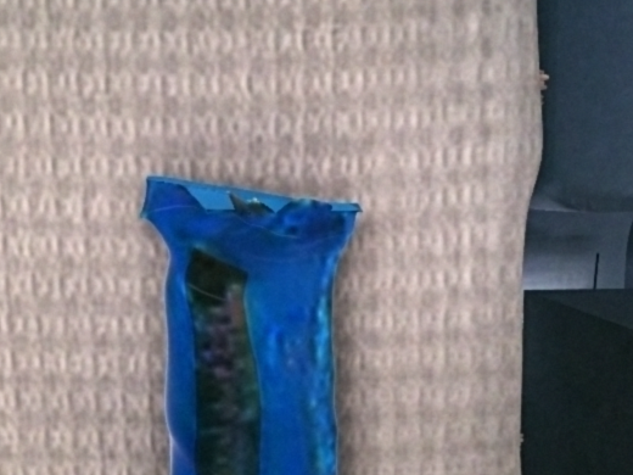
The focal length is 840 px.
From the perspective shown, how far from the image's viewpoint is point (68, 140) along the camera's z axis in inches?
9.41

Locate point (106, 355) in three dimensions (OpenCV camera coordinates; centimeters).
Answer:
(-6.2, 3.5, 24.4)

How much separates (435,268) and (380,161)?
0.115 ft

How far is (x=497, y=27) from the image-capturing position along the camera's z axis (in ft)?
0.81

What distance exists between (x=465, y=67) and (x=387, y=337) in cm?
8.0

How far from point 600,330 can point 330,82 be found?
0.28 meters

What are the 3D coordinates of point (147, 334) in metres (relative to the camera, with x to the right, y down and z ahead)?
(-0.050, 0.029, 0.244)

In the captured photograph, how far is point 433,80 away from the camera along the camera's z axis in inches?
9.71

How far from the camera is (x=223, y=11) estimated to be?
241mm

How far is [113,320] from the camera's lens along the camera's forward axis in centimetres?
24.3

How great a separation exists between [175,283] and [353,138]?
69 mm

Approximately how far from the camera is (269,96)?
243 mm

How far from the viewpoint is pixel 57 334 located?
242 millimetres

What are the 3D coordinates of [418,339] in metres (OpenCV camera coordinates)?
(0.030, 0.030, 0.251)

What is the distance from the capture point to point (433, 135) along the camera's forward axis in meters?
0.25

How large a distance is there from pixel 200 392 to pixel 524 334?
16.38 inches

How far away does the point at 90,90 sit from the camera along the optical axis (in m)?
0.24

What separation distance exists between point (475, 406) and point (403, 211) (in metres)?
0.06
